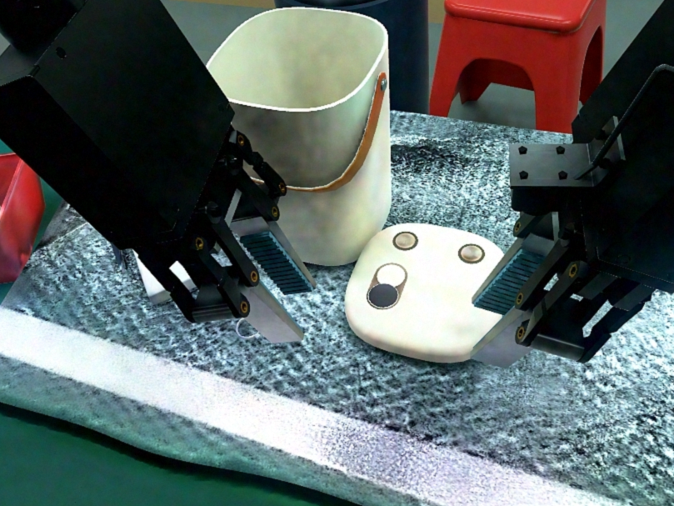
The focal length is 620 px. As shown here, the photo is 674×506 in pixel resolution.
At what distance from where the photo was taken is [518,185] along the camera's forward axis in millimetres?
265

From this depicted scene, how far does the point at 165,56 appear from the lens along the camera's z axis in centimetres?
29.2

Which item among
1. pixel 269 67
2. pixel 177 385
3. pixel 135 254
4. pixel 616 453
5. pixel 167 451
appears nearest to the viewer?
pixel 616 453

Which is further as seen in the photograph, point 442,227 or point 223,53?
point 442,227

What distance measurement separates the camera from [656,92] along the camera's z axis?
239 mm

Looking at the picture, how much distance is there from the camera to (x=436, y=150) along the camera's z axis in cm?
56.2

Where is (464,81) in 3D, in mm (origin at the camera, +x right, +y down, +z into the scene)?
(351, -472, 1704)

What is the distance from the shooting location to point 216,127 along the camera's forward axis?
0.32 m

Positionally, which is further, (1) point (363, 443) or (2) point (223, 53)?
(2) point (223, 53)

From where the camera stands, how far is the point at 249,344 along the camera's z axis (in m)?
0.45

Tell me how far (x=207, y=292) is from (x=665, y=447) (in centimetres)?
28.5

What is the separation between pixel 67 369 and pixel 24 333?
57mm

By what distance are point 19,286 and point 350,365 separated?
292mm

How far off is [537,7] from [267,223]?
3.420 feet

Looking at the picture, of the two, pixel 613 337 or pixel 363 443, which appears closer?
pixel 363 443

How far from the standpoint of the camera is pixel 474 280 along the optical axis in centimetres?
44.2

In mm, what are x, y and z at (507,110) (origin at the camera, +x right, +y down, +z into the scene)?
(483, -403, 1752)

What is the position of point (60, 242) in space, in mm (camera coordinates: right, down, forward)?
(-244, -10, 543)

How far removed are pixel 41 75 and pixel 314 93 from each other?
28.9cm

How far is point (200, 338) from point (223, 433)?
79 millimetres

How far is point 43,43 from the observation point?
0.24 meters

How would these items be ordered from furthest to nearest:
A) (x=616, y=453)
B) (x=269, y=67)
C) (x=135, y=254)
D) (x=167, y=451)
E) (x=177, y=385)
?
1. (x=135, y=254)
2. (x=269, y=67)
3. (x=177, y=385)
4. (x=167, y=451)
5. (x=616, y=453)

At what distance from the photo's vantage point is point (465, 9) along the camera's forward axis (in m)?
1.24
